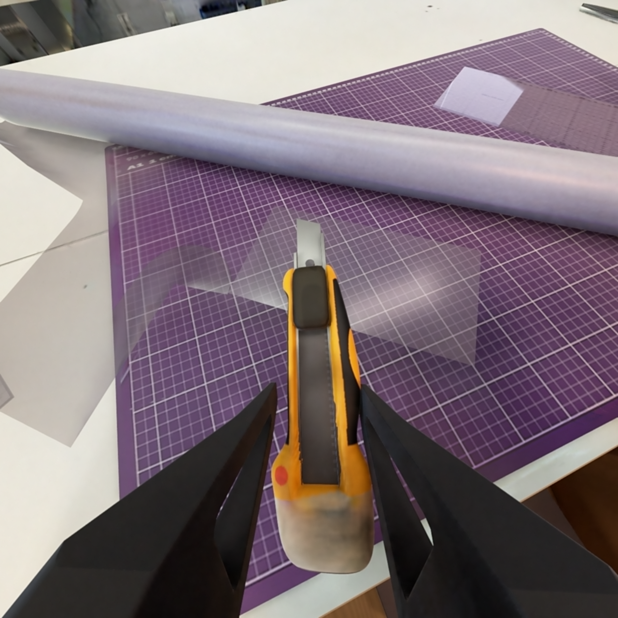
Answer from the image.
Input: The clear ruler located at <505, 99>: less than 100 mm from camera? Yes or no?
Output: No.
Input: Please report the distance between the lens and the spot at <304, 400>. Measure in millimetres.
Output: 102 mm.
Input: What's the distance to the spot at <185, 160> from the camera position (millimetres)?
Output: 313 mm.
Input: Distance of the spot at <301, 444> from the lens (millimetres)?
Output: 96 mm.
Input: Tell me the distance between the spot at <301, 444> and the clear ruler located at <505, 99>. Measure in millimetres.
Output: 590 mm.
